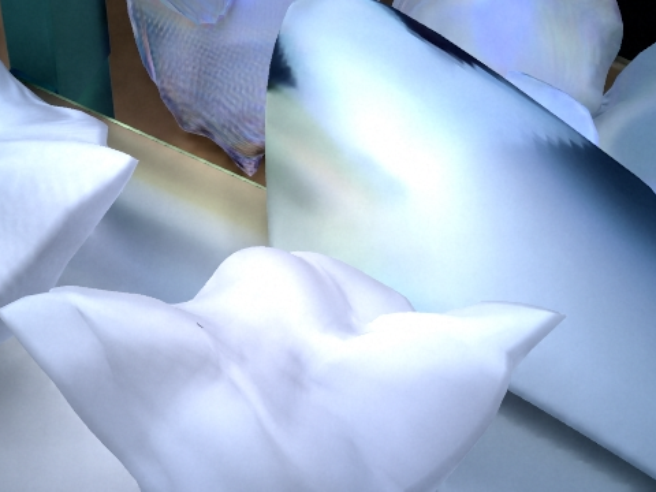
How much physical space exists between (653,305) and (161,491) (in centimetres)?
30.9

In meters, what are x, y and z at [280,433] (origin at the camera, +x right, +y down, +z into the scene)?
(-0.022, 0.087, 1.285)

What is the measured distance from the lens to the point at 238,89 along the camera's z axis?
1.922 metres

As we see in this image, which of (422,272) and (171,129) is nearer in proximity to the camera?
(422,272)

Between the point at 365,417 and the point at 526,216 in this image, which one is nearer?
the point at 365,417

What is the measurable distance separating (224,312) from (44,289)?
0.149 m

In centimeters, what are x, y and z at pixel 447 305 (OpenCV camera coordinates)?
(6.3, 3.1, 147.6)

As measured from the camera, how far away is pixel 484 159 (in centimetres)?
151.3

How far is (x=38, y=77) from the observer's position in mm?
1599

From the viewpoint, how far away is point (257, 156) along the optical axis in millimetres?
2009

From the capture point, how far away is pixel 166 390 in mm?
1293

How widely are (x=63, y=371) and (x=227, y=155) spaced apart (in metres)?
0.742

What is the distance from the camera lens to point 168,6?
1845 millimetres

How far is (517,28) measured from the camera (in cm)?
182.3

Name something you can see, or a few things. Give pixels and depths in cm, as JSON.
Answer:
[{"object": "white crumpled bag", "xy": [340, 409], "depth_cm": 130.3}]

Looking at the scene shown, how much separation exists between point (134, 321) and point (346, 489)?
0.126m

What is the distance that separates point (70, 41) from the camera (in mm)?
1580

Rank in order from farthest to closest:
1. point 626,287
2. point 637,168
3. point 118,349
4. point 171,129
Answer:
point 171,129, point 637,168, point 626,287, point 118,349
